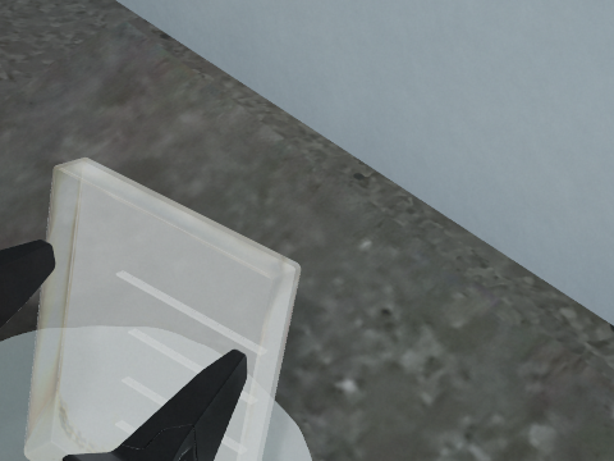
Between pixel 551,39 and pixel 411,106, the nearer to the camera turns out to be pixel 551,39.
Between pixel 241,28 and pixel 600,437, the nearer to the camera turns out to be pixel 600,437.
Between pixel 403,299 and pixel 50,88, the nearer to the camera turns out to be pixel 403,299.
